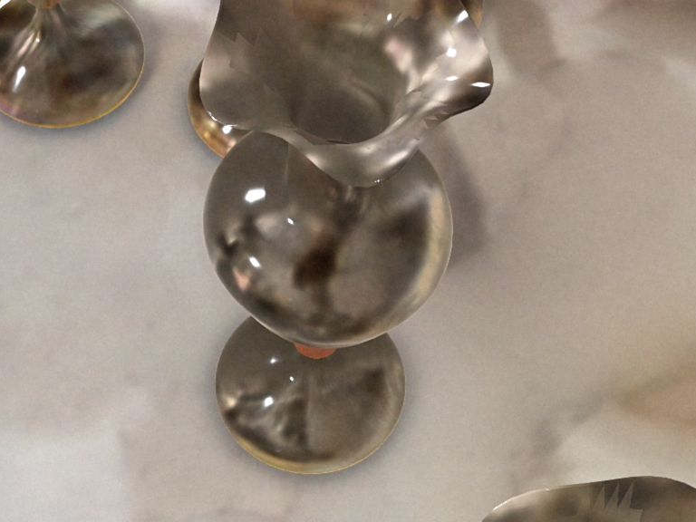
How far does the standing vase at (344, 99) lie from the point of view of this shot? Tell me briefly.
Somewhere near 0.406m.

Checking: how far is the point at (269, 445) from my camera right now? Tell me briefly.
I'd estimate 0.548m.

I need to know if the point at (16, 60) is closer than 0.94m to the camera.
Yes

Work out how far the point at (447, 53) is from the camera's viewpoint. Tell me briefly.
0.367m, roughly.

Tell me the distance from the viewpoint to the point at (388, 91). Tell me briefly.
About 0.387m.

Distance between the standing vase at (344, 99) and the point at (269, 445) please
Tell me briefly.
Just about 0.195m.

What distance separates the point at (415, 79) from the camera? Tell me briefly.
The depth is 0.374m.

